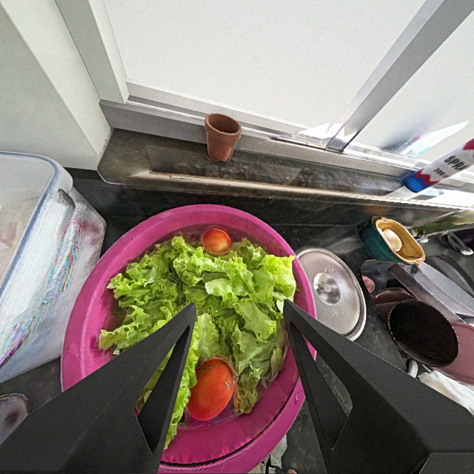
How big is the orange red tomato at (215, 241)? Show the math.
True size ≈ 4.9 cm
Edge pixels: (202, 241), (230, 241)
Size in the image = 230 − 202 = 28 px
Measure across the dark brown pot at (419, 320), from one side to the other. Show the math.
True size ≈ 13.8 cm
Edge pixels: (394, 343), (446, 317)
Size in the image = √((446 − 394)² + (343 − 317)²) = 58 px
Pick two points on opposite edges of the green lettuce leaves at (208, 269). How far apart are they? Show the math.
True size ≈ 9.6 cm
Edge pixels: (181, 280), (242, 257)
Size in the image = √((242 − 181)² + (280 − 257)²) = 65 px
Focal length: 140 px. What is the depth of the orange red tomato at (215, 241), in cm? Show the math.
Depth = focal length × true size / size in the image = 140 × 4.9 / 28 = 24.5 cm
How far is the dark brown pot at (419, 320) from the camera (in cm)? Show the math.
Depth = focal length × true size / size in the image = 140 × 13.8 / 58 = 33.3 cm
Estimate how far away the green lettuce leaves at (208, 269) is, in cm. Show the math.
Depth = focal length × true size / size in the image = 140 × 9.6 / 65 = 20.7 cm
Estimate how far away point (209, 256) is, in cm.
23.8
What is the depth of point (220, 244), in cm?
24.0
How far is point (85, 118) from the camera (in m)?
0.166
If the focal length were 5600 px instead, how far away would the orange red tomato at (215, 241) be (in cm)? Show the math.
Depth = focal length × true size / size in the image = 5600 × 4.9 / 28 = 980.0 cm
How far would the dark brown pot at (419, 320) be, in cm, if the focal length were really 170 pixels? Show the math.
Depth = focal length × true size / size in the image = 170 × 13.8 / 58 = 40.4 cm
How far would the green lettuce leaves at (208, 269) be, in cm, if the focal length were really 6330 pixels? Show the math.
Depth = focal length × true size / size in the image = 6330 × 9.6 / 65 = 934.9 cm
